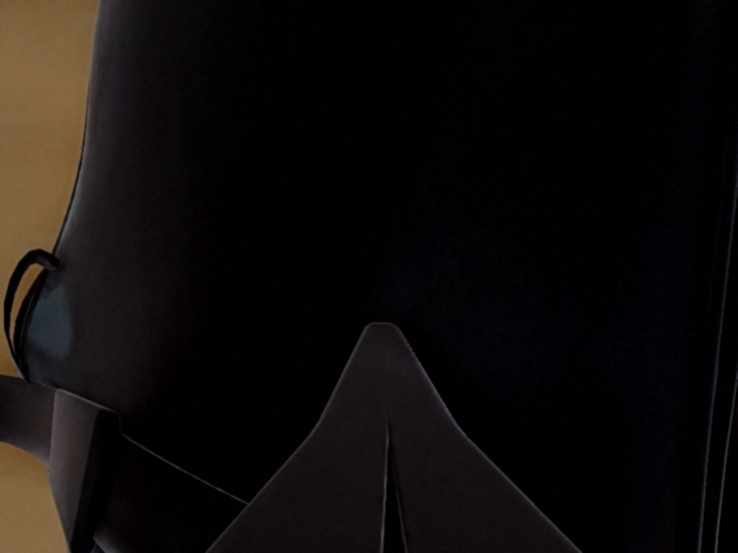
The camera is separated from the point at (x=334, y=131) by 124 millimetres.
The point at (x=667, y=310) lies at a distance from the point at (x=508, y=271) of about 21 millimetres.
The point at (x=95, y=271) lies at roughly 187 millimetres from the camera.
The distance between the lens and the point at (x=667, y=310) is 90 millimetres.
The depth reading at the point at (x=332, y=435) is 70 millimetres.
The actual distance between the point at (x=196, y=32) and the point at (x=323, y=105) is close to 48 millimetres.
